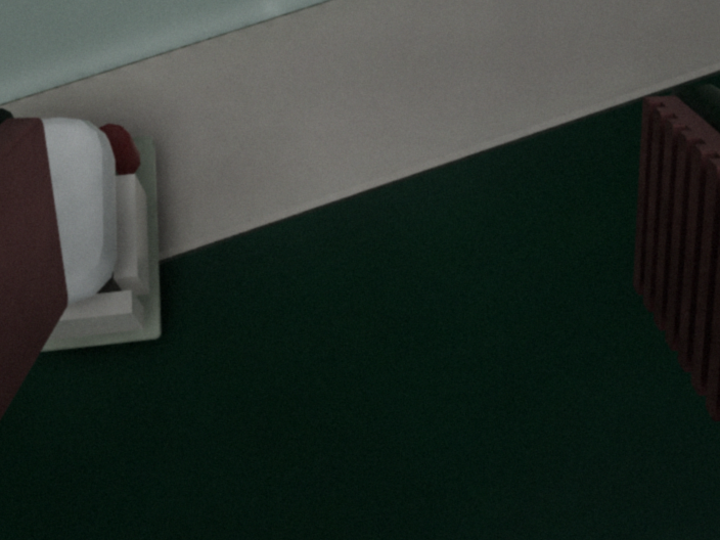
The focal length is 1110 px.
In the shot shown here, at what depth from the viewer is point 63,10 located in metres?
0.217

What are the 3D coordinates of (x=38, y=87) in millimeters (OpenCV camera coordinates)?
(-61, -35, 211)

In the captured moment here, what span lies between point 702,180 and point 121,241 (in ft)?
0.369

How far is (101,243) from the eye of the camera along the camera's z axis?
16.9 centimetres

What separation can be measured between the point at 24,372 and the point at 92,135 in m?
0.087

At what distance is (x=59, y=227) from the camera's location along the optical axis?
17.0cm

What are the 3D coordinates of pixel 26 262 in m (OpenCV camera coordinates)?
(-0.029, -0.001, 0.097)

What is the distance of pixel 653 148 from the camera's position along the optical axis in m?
0.100

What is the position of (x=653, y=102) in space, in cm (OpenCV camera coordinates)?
(2.7, -1.5, 10.0)

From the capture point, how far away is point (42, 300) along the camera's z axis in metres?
0.102

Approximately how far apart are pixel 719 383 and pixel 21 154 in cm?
6.1

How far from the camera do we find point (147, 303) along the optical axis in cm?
18.3

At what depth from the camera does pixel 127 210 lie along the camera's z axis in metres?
0.180

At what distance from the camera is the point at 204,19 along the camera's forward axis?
21.5 centimetres

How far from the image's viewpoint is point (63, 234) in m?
0.169
